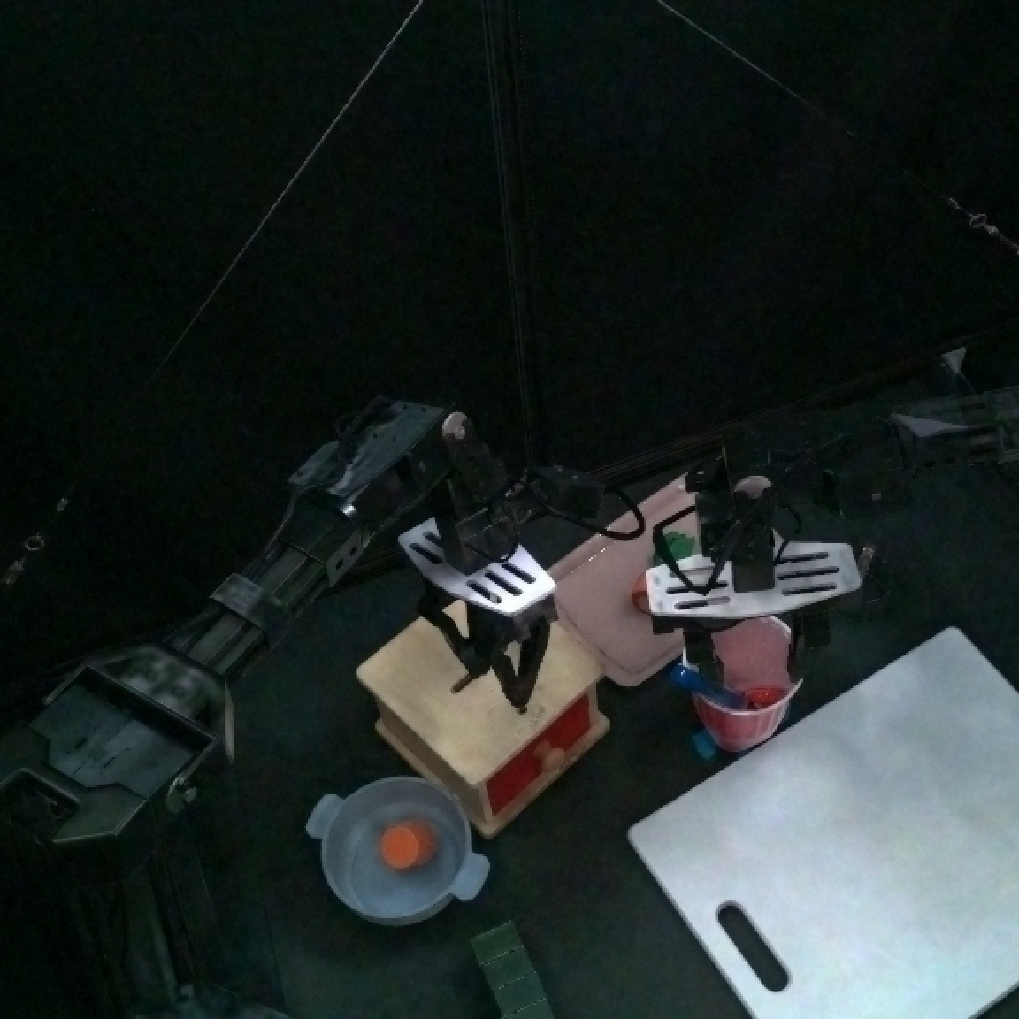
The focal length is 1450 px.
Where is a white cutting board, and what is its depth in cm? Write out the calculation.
Pixel: (1002, 825)
Endpoints: (808, 716), (1004, 996)
Size in pixels = √((1004 - 808)² + (996 - 716)²) = 342 px
Actual size ≈ 27.5 cm
Depth = focal length · actual size / size in pixels = 1450 · 27.5 / 342 = 116.6 cm
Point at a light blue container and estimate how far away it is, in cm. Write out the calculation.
Pixel: (361, 878)
Endpoints: (325, 878), (466, 818)
Size in pixels = √((466 - 325)² + (878 - 818)²) = 153 px
Actual size ≈ 12.0 cm
Depth = focal length · actual size / size in pixels = 1450 · 12.0 / 153 = 113.7 cm
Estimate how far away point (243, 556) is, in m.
1.313
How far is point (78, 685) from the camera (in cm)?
81.5
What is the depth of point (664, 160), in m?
1.150
